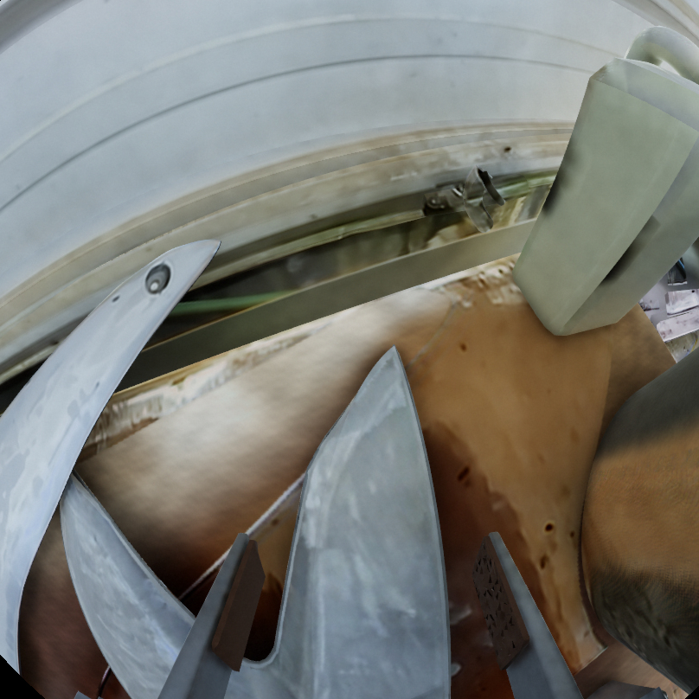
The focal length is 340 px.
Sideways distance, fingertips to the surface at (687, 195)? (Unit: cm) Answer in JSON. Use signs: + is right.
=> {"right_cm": 15.2}
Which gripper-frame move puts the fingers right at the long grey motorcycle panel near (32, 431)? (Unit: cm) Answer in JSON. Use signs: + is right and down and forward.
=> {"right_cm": -22.6, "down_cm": -1.2, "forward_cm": 3.8}
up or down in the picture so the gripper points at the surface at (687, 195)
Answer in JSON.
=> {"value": "up"}
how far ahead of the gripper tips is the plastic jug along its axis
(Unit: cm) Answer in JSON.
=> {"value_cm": 4.8}
